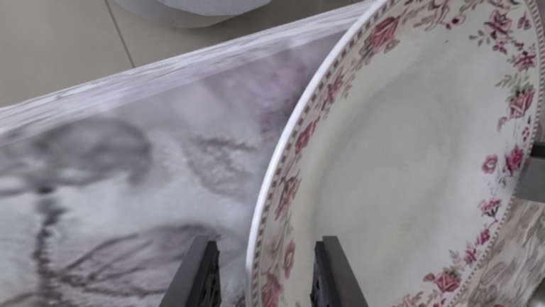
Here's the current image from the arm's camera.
Input: Estimate the camera's range to the surface at (509,51). Give it in inches.
Output: 4.6 inches.
Input: whats closer to the camera the surface at (407,197) or the surface at (157,303)
Output: The surface at (157,303).
Input: Estimate how far from the lens the surface at (150,33) is. Give it in inches.
Output: 27.2 inches.
Input: How far away does the surface at (254,229) sit from the point where this was shot? Give it in inches.
Output: 2.6 inches.
Input: How far is the surface at (526,99) from where the picture was taken? Give it in inches.
Output: 5.3 inches.
Input: How far away from the viewer does the surface at (168,117) sit? Give it in inches.
Output: 2.9 inches.
Input: Checking: how far is the surface at (509,51) from the surface at (407,197)? Give it in inches.
Output: 3.2 inches.
Input: what's the real distance the surface at (168,117) to the surface at (254,229)
Give it in inches.
Output: 1.6 inches.
